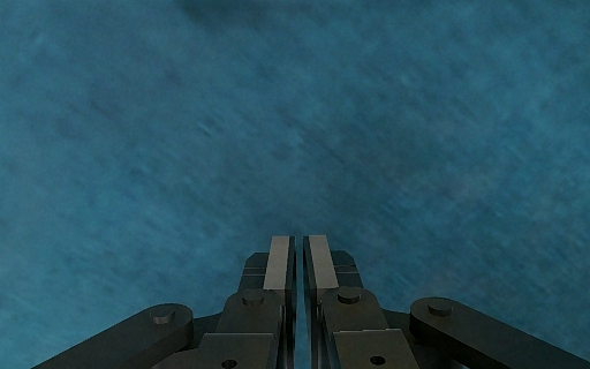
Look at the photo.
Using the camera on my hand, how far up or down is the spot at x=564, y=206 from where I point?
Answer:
Up: 1.2 cm.
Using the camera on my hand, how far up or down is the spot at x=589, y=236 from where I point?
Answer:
Up: 0.1 cm.
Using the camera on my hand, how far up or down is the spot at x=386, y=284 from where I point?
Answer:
Down: 1.7 cm.
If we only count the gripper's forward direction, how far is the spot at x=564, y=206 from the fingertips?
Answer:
Approximately 2.6 cm.
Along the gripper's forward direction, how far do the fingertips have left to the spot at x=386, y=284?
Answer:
Approximately 2.9 cm.
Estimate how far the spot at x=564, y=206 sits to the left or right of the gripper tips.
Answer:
Right: 8.8 cm.
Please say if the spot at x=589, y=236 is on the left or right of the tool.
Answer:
Right.
